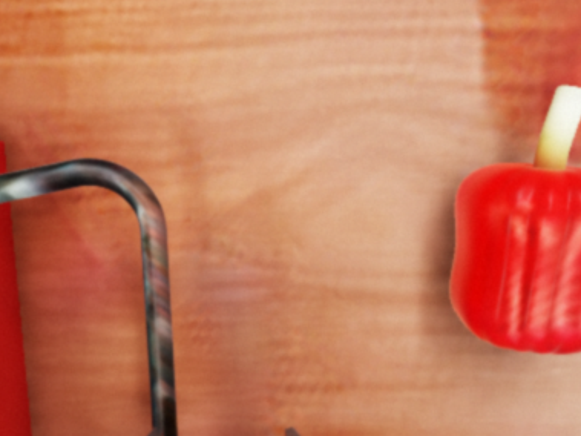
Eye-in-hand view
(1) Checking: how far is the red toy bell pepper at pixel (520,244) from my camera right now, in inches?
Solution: Looks like 6.3 inches.
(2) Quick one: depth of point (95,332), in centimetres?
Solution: Estimated at 19.5 centimetres.
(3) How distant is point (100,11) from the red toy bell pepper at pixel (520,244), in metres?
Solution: 0.147 metres
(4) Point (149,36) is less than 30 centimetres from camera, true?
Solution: Yes
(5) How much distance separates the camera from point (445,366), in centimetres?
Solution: 20.4 centimetres.
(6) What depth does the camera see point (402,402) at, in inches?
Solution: The depth is 8.1 inches.
